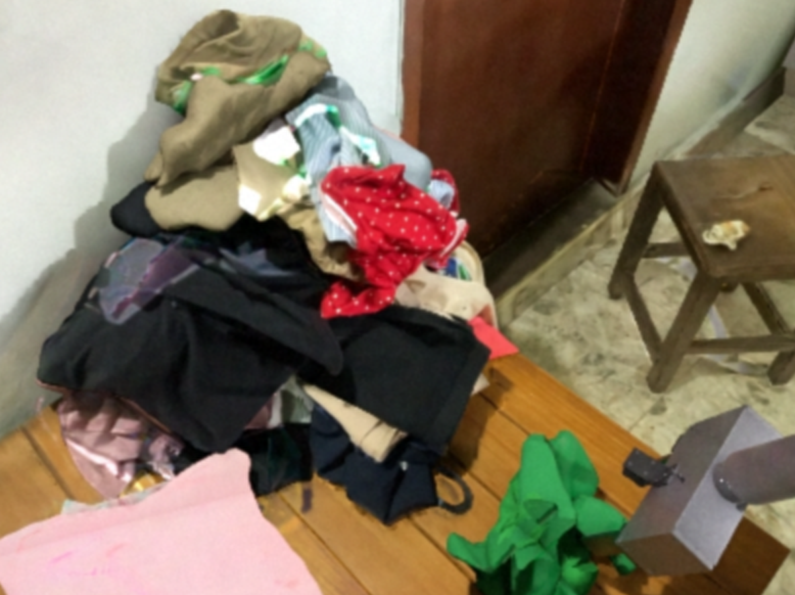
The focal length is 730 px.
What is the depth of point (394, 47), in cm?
113.7
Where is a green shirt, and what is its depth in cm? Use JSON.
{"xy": [555, 511], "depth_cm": 72.8}
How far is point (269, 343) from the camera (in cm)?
87.4
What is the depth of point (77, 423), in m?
0.953
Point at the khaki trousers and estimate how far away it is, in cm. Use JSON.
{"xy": [243, 92], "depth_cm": 84.7}
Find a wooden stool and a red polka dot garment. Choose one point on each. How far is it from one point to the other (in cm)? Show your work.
Wooden stool: pixel (780, 214), depth ≈ 162.2 cm
Red polka dot garment: pixel (390, 233), depth ≈ 83.9 cm
Offset in the image plane ≈ 95.1 cm
Depth offset = 162.2 − 83.9 = 78.3 cm
Total distance = √(offset in the image plane² + depth offset²) = √(95.1² + 78.3²) = 123.2 cm
